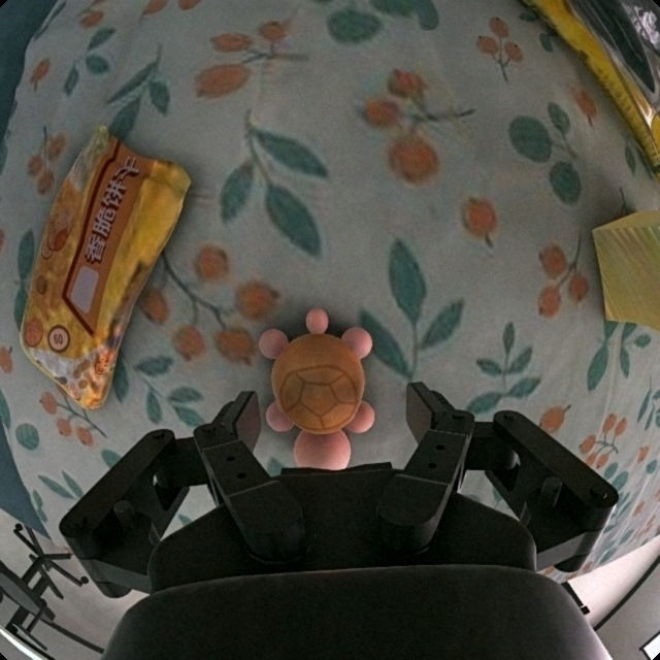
To center the spot at pixel x=559, y=105 on the tool axis, the gripper moves 157 mm right and 189 mm up.
For alignment with the spot at pixel x=413, y=217, the direction of travel is right.
Laterally, the spot at pixel x=607, y=377 lies away from the gripper tips by 217 mm right.
The estimated depth of the spot at pixel x=607, y=377 from the camera is 180 mm.
